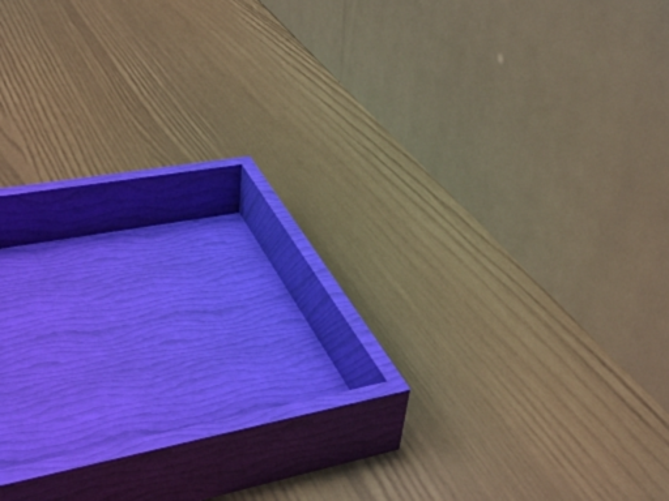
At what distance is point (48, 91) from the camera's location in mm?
754

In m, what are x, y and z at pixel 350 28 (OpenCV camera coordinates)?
(0.012, -0.168, 0.779)

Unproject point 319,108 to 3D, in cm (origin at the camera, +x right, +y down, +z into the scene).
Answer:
(-1.1, -10.6, 77.3)

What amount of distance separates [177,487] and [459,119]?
1.064ft

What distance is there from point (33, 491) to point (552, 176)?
0.330 meters

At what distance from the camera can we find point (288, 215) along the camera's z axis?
1.892ft

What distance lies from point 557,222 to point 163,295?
22.5 cm

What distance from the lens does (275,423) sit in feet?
1.459

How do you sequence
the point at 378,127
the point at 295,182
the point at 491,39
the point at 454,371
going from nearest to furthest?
the point at 454,371 < the point at 491,39 < the point at 295,182 < the point at 378,127

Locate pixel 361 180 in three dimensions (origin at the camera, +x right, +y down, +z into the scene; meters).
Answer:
(0.018, -0.047, 0.693)

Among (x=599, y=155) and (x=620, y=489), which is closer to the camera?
(x=620, y=489)

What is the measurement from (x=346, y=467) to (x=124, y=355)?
0.422 feet

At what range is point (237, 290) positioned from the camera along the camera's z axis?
1.883ft

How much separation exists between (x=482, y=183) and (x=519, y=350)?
13.2 cm

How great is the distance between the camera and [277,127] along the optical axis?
74.3cm

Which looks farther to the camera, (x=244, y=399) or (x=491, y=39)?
(x=491, y=39)

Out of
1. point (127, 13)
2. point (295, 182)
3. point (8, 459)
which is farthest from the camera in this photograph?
point (127, 13)

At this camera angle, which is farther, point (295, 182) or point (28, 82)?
point (28, 82)

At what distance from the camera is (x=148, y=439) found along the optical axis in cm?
42.8

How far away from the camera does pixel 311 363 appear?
530 millimetres

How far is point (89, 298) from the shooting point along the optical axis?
556 mm

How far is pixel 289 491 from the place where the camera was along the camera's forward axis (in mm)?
464

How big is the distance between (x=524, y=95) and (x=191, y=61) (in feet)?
1.054
